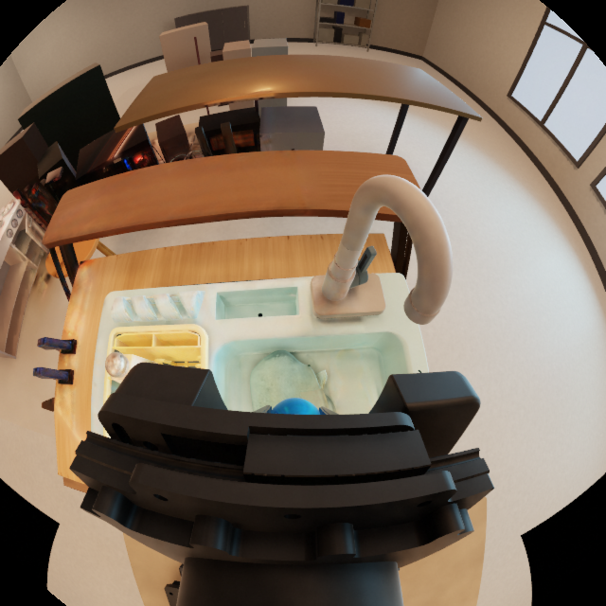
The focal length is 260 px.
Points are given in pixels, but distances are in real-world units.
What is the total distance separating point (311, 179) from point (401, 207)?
270 millimetres

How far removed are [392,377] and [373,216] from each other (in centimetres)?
13.8

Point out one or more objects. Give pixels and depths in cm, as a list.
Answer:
- faucet spout [366,209]: 15.7 cm

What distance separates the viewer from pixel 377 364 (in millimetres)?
323

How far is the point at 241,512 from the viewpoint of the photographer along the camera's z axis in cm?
2.8

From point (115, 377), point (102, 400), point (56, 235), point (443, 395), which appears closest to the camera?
point (443, 395)

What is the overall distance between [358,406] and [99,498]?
30.7 centimetres

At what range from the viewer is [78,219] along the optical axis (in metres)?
0.317

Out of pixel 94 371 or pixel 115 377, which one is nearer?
pixel 115 377

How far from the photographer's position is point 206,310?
0.918ft

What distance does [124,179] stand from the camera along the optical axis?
35.2 centimetres

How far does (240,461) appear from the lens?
44 mm

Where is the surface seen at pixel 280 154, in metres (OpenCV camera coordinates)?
(-0.035, -0.236, 0.375)

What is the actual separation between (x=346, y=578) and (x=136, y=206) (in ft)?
1.436

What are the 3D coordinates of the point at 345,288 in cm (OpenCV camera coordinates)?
(4.1, -1.4, 25.5)

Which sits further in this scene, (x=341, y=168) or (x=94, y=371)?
(x=341, y=168)

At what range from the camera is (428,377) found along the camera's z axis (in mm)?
51

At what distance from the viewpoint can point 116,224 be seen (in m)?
0.311
